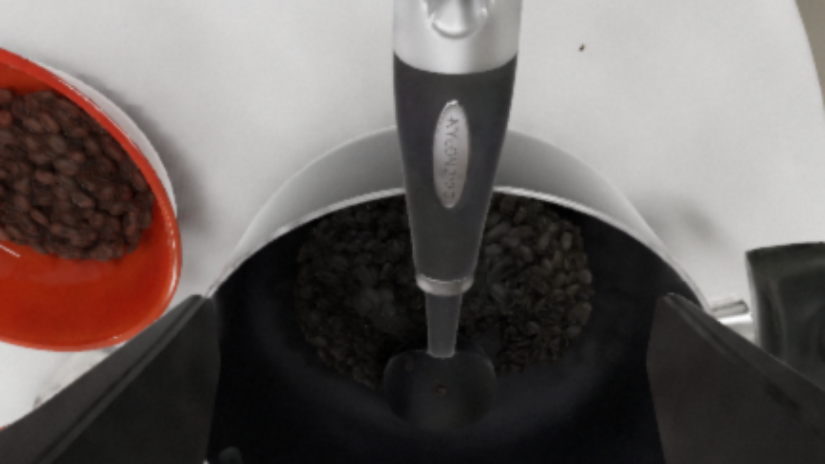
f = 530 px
For alignment with the black ladle at (451, 54), how should the TCP move across and up or down in its own frame? Use inches.
0.2 right and 1.5 up

Q: in the tool frame, how should the end effector translate to align with the spot at pixel (559, 58)? Use inches.
2.6 right and 1.4 up

What's the left-right separation from the fingertips to the spot at pixel (624, 227)? Use inches.
2.8 right

Estimate the distance between the fingertips and the spot at pixel (267, 164). Use inches.
9.3

Estimate how much forward motion is left before the fingertips draw level with the black ladle at (451, 54). Use inches.
2.0

